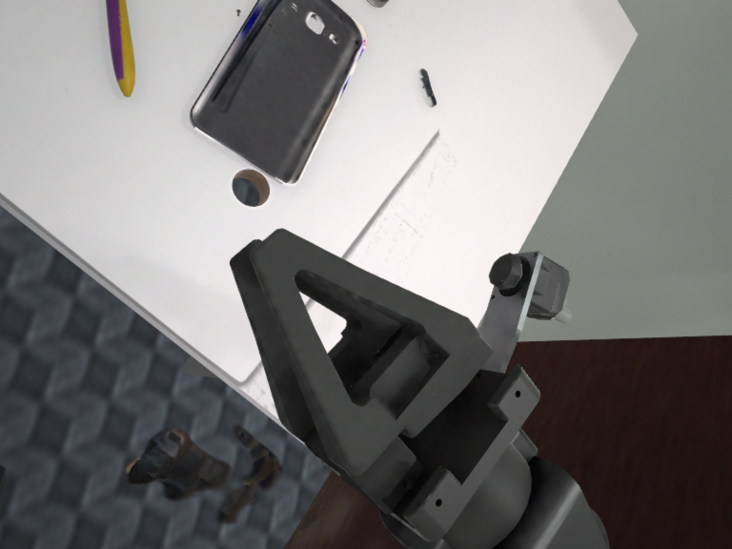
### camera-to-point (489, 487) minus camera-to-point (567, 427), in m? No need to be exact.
Around -0.53 metres.

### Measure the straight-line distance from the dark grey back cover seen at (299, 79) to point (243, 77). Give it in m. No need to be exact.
Around 0.04 metres.

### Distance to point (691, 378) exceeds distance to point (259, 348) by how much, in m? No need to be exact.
Around 0.43 metres.

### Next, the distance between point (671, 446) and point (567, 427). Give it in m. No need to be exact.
Around 0.15 metres.

